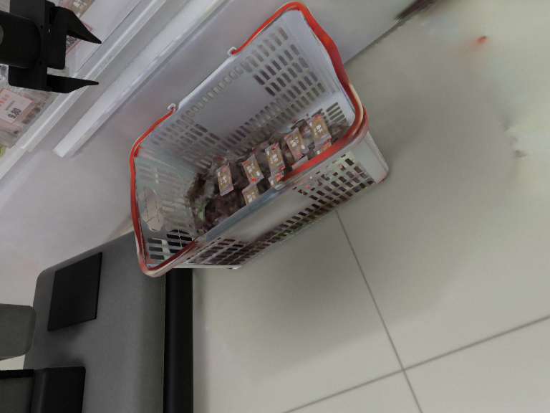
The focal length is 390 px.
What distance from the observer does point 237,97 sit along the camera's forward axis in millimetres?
808

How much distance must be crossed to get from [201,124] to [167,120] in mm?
73

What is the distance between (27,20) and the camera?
44.3 cm

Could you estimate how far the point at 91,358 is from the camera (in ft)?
2.610

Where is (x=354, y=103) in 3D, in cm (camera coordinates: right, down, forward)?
(11.0, -14.3, 53.7)

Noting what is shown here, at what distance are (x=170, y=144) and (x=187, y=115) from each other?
0.091 metres

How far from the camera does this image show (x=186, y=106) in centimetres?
80.0

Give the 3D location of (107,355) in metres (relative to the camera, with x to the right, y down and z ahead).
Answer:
(-0.333, 0.297, 0.766)

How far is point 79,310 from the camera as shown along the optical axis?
86.0cm

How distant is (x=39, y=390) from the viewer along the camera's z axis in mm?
722

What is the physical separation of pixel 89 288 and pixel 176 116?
0.430m

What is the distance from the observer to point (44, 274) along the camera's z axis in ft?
3.356

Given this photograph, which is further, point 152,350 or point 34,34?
point 152,350

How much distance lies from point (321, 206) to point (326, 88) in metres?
0.279

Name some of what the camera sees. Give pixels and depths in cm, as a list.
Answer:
- brown snack [250, 169]: 85.6 cm

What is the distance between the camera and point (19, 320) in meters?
0.719

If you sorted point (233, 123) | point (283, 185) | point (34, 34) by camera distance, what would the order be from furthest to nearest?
point (233, 123) → point (283, 185) → point (34, 34)

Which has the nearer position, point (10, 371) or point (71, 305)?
point (10, 371)
